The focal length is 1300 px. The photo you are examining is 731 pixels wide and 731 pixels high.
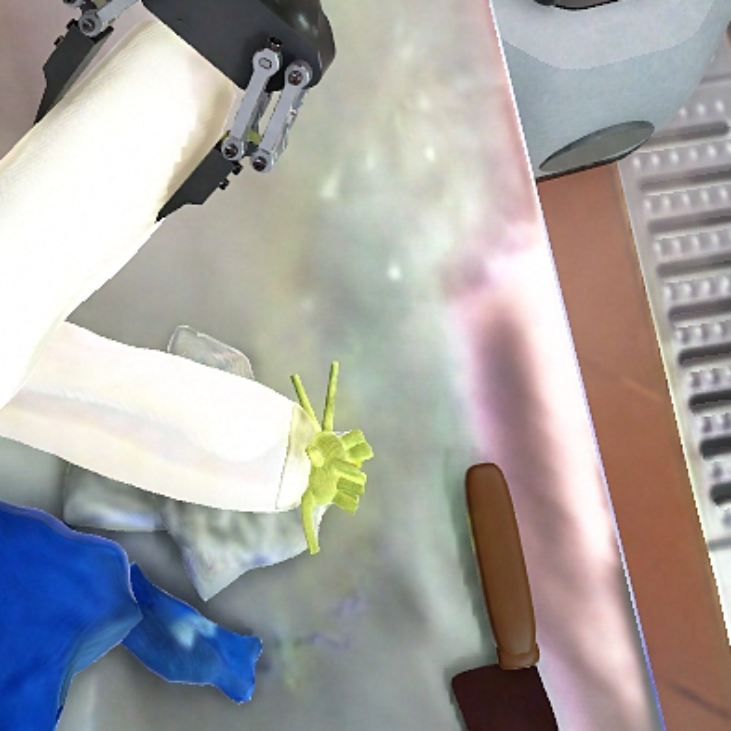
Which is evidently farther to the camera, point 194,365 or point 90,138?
point 194,365

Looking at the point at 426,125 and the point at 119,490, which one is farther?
the point at 426,125

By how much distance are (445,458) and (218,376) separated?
15.8 centimetres

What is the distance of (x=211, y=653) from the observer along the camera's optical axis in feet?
2.31

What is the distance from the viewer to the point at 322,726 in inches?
28.94

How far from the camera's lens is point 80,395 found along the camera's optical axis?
2.162ft

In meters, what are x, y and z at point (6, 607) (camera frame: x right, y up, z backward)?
(-0.188, -0.126, -0.681)

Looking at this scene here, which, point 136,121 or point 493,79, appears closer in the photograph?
point 136,121

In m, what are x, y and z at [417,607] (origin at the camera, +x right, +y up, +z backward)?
(0.029, -0.137, -0.753)

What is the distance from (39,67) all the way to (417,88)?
228 millimetres

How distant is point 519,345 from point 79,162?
1.095 ft

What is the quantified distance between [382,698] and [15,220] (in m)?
0.36

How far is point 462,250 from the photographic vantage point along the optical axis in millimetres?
786

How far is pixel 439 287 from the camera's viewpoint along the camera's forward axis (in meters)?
0.78

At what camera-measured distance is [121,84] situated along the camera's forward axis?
0.54 m

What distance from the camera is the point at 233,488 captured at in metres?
0.66

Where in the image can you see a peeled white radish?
[153,86]

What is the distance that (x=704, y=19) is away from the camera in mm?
1407
